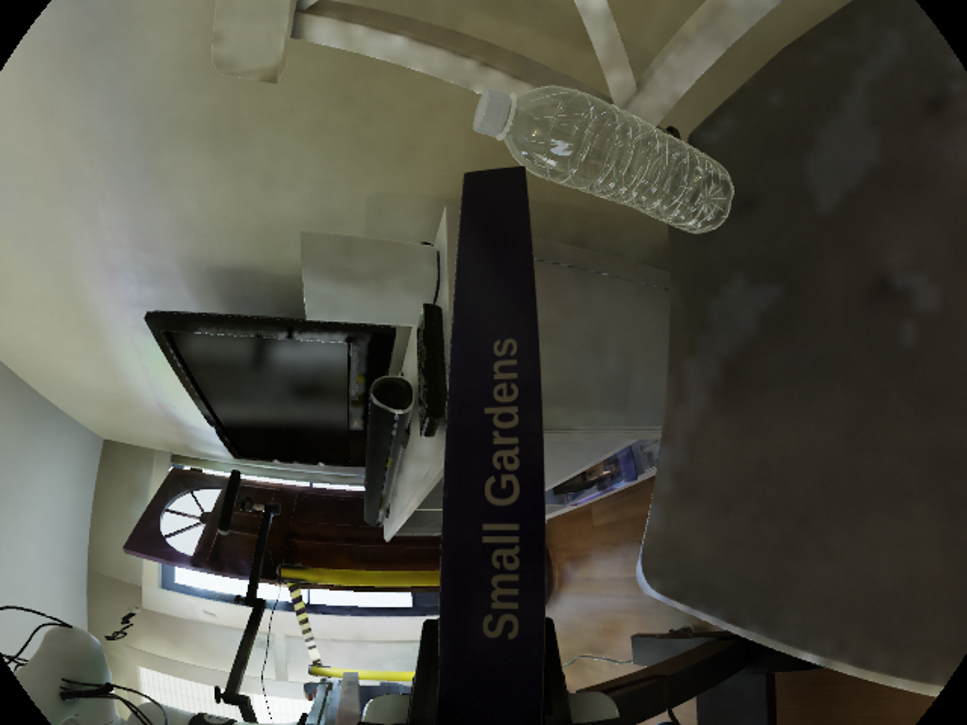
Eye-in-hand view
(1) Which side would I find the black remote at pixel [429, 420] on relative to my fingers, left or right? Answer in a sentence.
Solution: To grasp the black remote at pixel [429, 420], the jaws have to slide left.
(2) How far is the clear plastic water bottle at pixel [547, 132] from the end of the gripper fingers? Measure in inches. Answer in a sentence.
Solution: Measured at the fingertips, my distance to the clear plastic water bottle at pixel [547, 132] is 9.1 in.
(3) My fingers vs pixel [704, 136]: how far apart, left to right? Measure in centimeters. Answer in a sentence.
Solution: Measured left/right from the fingertips, pixel [704, 136] sits 18.6 cm right.
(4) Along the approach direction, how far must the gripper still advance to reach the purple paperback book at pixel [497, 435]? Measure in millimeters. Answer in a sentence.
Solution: Counting only the direction the gripper points, the purple paperback book at pixel [497, 435] is ahead of the jaw tips by 14 mm.
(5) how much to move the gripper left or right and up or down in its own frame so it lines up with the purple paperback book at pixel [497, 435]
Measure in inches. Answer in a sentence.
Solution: The sideways and vertical offset from the gripper's axis to the purple paperback book at pixel [497, 435] is 0.1 in right and 2.6 in up.
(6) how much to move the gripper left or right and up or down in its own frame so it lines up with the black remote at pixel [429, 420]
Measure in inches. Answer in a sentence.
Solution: To line the gripper up with the black remote at pixel [429, 420] in its own frame, it should move 2.2 in left and 1.9 in down.
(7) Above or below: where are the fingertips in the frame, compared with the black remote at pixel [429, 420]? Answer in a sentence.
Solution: In the frame, the fingertips are below the black remote at pixel [429, 420].
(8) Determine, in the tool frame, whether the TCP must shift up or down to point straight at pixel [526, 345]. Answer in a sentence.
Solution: To aim directly at pixel [526, 345], the end effector must shift, in its own frame, up.
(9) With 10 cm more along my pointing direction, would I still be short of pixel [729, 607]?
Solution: no
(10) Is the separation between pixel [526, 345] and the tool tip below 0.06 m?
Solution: no
